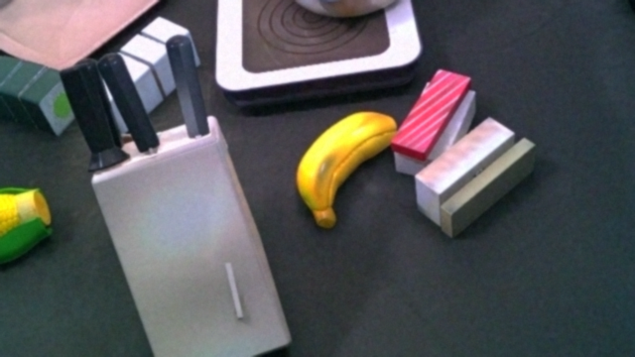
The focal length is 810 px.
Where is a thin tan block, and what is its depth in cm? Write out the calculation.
Location: (511, 167)
Opposite edges: (441, 226), (535, 147)
Size in pixels = sqrt((535 - 441)^2 + (226 - 147)^2) = 123 px
Physical size ≈ 8.1 cm
Distance from the camera = focal length * physical size / size in pixels = 810 * 8.1 / 123 = 53.3 cm
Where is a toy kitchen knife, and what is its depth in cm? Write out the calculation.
Location: (143, 133)
Opposite edges: (119, 110), (140, 99)
Size in pixels = sqrt((140 - 119)^2 + (110 - 99)^2) = 24 px
Physical size ≈ 1.2 cm
Distance from the camera = focal length * physical size / size in pixels = 810 * 1.2 / 24 = 40.5 cm
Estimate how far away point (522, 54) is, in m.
0.614
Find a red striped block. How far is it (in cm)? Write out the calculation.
Location: (440, 104)
Opposite edges: (415, 104), (447, 125)
Size in pixels = sqrt((447 - 415)^2 + (125 - 104)^2) = 38 px
Physical size ≈ 2.6 cm
Distance from the camera = focal length * physical size / size in pixels = 810 * 2.6 / 38 = 55.4 cm
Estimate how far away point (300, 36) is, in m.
0.613
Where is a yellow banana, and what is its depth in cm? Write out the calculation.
Location: (319, 178)
Opposite edges: (308, 206), (373, 112)
Size in pixels = sqrt((373 - 308)^2 + (206 - 112)^2) = 114 px
Physical size ≈ 8.1 cm
Distance from the camera = focal length * physical size / size in pixels = 810 * 8.1 / 114 = 57.6 cm
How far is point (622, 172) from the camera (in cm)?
53.0
